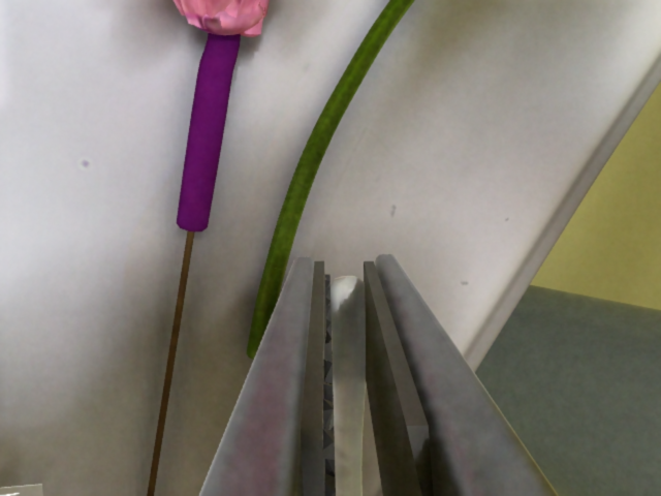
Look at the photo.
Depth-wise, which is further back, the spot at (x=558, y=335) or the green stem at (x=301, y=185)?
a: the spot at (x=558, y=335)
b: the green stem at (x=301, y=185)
a
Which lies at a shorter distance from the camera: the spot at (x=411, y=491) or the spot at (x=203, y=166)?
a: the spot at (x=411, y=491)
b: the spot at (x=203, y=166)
a
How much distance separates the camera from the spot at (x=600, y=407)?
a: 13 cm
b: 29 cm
b
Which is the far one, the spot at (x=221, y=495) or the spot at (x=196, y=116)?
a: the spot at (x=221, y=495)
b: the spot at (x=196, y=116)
b
